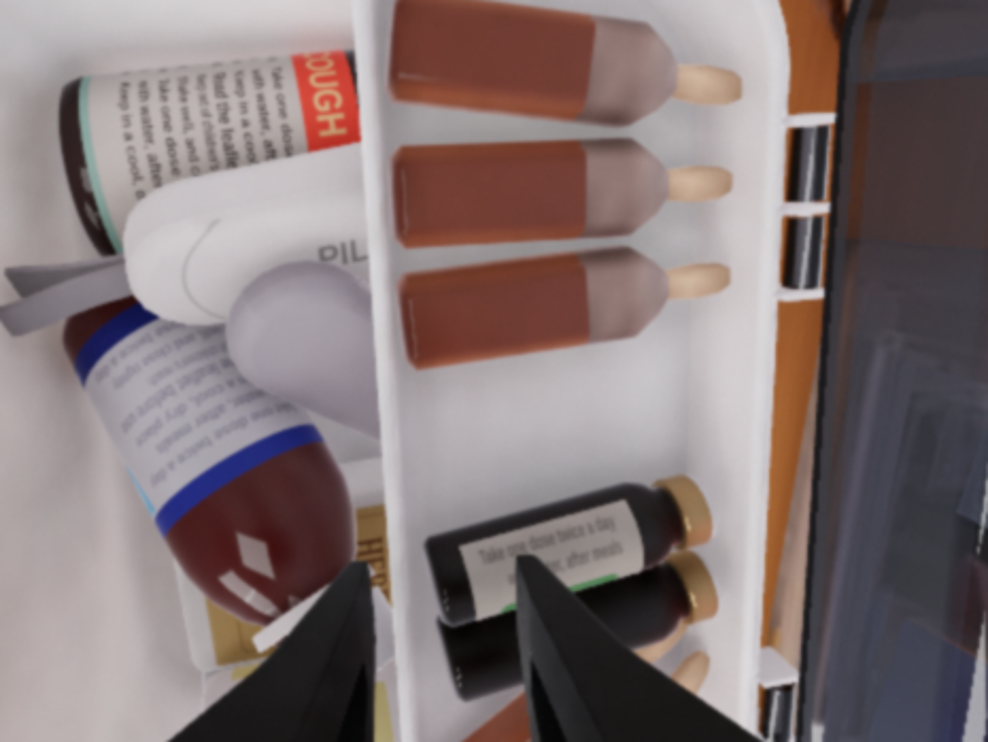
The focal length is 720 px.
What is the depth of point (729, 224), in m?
0.137
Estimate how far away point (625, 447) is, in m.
0.153
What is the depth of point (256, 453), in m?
0.162
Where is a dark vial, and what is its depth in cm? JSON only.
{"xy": [674, 513], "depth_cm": 14.1}
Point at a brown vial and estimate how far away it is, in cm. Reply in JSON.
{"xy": [464, 198], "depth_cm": 12.2}
